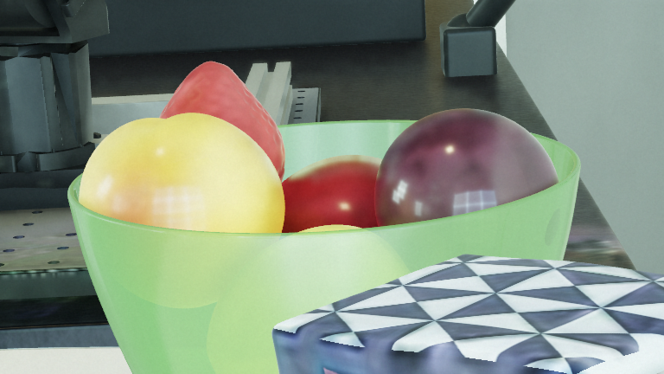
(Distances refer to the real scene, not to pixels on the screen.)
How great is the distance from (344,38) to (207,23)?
0.120 m

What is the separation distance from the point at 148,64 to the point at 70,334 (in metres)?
0.739

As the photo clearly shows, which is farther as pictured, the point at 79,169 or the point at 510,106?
the point at 510,106

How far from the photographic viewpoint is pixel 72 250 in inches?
31.64

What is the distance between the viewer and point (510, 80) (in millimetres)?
1276

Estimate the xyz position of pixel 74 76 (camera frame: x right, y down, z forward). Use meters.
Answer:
(-0.133, -0.057, 0.891)

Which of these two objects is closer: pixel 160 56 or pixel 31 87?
pixel 31 87

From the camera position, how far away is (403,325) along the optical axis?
361mm

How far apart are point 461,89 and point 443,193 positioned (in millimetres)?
787

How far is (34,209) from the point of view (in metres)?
0.890

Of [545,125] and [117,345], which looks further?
[545,125]

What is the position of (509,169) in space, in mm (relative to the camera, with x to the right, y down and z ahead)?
(49, -5, 473)

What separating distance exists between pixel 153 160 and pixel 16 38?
0.427 meters

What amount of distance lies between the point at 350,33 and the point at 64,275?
756 millimetres

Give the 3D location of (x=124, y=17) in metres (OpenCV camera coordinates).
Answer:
(-0.179, -0.146, 1.495)

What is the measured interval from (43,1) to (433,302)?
0.523 m

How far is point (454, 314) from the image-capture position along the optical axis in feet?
1.202

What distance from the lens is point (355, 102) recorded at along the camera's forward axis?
1.221 meters

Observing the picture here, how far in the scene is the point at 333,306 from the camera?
380mm

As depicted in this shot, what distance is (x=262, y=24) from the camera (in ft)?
4.906

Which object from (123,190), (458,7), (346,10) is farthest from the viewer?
(458,7)

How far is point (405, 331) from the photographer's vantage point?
357mm

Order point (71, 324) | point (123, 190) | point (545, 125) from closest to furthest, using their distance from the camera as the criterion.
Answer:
point (123, 190), point (71, 324), point (545, 125)
